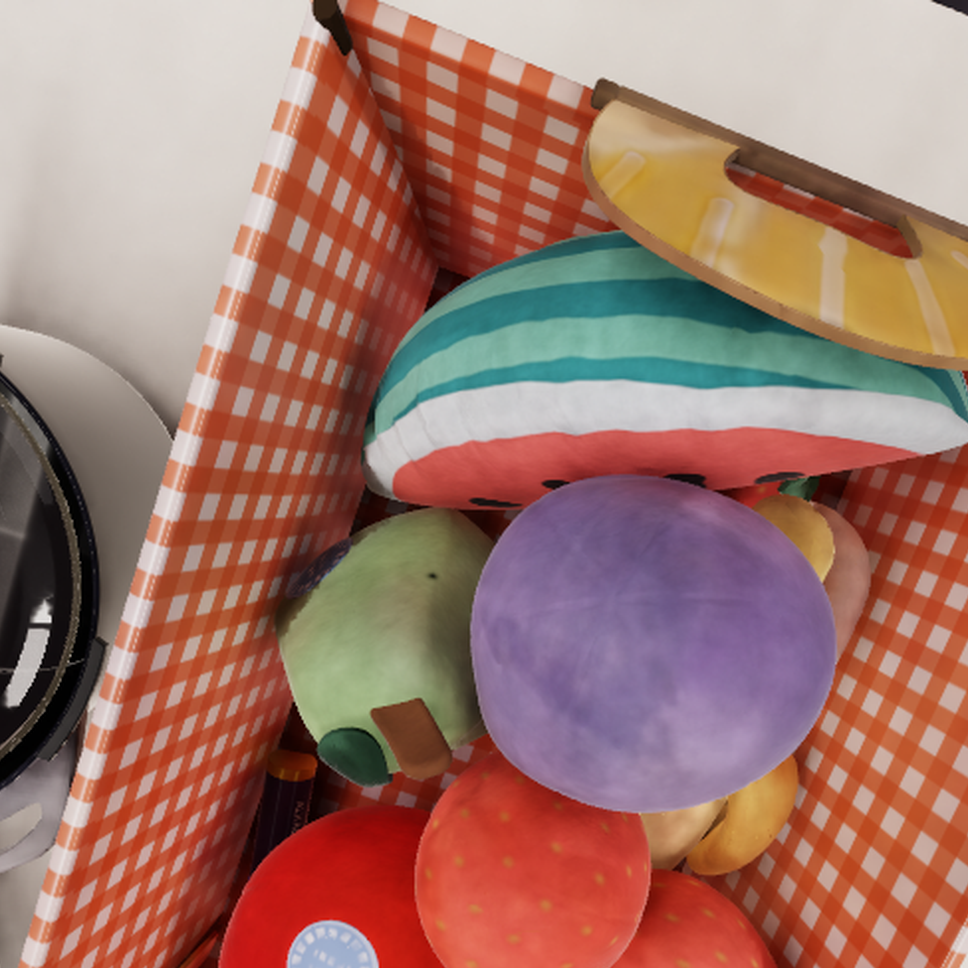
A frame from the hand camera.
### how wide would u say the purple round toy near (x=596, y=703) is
64 mm.

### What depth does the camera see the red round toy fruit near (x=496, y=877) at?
168 mm.

